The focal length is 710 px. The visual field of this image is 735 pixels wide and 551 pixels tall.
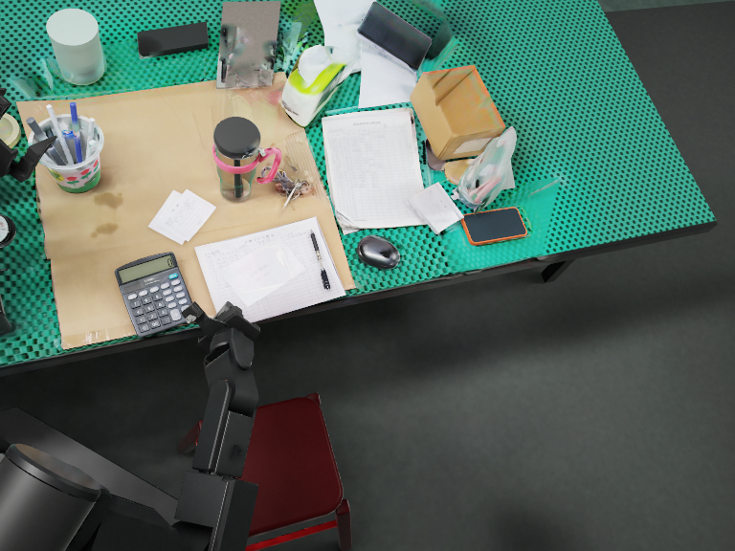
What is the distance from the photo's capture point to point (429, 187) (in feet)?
5.398

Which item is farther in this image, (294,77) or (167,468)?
(167,468)

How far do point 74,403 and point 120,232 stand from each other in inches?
31.72

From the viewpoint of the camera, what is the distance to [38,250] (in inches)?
56.22

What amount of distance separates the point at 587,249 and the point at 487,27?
690mm

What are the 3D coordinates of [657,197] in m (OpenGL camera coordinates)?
(0.730, 0.196, -1.793)

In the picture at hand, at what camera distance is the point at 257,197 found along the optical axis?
1.568m

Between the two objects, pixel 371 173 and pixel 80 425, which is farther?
pixel 80 425

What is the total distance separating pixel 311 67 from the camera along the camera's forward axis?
1643 millimetres

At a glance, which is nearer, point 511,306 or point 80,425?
point 80,425

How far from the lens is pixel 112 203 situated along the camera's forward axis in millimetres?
1496

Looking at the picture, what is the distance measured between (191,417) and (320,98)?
3.337ft

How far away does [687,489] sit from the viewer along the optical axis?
228.7cm

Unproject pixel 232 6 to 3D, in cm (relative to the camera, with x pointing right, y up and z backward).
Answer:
(-33.9, 67.4, -178.5)

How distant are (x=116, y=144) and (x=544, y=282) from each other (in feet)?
5.087

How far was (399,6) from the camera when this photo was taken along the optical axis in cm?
191.2

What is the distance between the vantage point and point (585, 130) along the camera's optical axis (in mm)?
1844

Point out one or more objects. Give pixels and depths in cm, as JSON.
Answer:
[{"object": "brown cardboard box", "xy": [457, 132], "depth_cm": 163.1}, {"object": "dark grey calculator", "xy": [150, 293], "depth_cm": 140.5}, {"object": "grey rectangular slab", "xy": [252, 44], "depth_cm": 174.0}, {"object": "black rectangular box", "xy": [175, 38], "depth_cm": 169.7}]
